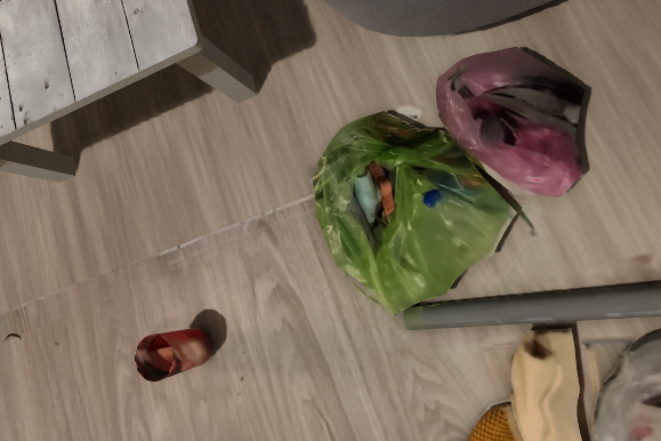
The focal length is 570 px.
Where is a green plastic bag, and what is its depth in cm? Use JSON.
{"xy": [370, 177], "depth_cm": 74.4}
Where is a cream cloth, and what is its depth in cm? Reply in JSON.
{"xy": [543, 410], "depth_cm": 63.6}
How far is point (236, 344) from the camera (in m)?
0.81
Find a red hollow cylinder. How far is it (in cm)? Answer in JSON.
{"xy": [155, 361], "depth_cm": 77.5}
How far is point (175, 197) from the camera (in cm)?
89.4
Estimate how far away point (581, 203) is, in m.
0.70
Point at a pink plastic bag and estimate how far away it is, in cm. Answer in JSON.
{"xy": [505, 115], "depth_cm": 68.3}
